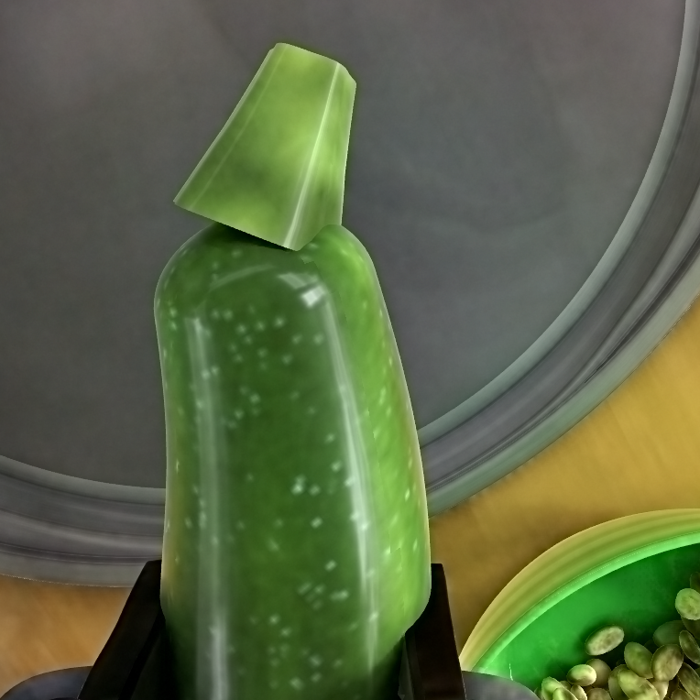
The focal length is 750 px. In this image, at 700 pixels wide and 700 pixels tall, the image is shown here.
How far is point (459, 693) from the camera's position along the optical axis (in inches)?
4.05

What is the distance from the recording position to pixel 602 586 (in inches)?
9.81

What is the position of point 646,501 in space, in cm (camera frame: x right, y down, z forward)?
(9.7, 4.9, 24.4)

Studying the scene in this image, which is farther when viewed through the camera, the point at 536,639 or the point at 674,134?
the point at 536,639

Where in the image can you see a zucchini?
(279, 468)

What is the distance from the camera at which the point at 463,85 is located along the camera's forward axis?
20.7cm

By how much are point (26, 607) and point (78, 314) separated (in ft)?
0.34

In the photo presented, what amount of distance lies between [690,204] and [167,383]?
0.541ft

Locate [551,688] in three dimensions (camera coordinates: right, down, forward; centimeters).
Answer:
(6.6, 11.0, 24.8)

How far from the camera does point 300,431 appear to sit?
0.336 ft

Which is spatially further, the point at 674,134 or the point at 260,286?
the point at 674,134

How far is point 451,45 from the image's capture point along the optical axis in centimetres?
20.4

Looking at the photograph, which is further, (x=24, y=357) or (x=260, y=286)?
(x=24, y=357)

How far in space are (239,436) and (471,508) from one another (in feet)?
0.51

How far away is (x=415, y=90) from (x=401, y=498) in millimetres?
135

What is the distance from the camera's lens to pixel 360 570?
0.11 meters

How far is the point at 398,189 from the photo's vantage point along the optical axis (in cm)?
21.4

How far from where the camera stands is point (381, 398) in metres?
0.11
